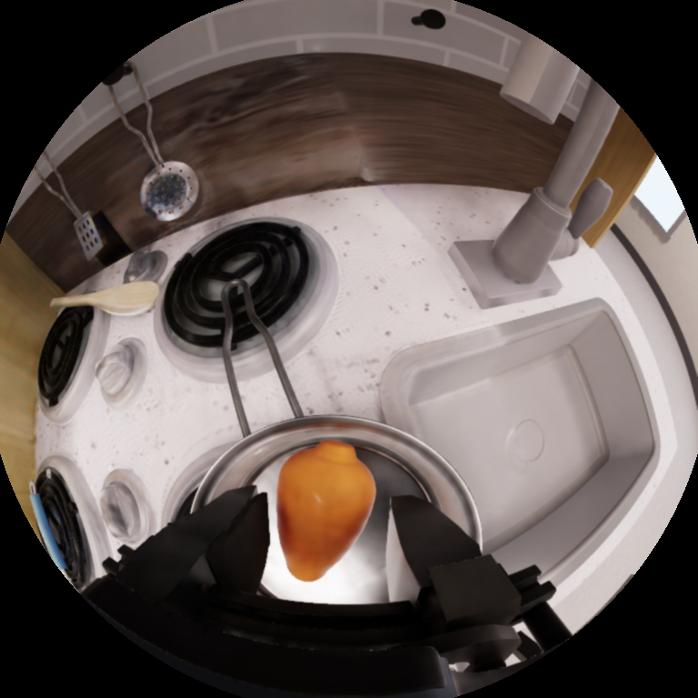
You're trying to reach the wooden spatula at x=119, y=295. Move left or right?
left
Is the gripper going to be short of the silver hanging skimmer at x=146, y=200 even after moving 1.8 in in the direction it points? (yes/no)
yes
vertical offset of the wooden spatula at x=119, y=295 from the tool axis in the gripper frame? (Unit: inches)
3.9 in up
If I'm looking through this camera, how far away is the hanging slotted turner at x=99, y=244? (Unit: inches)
5.3 in
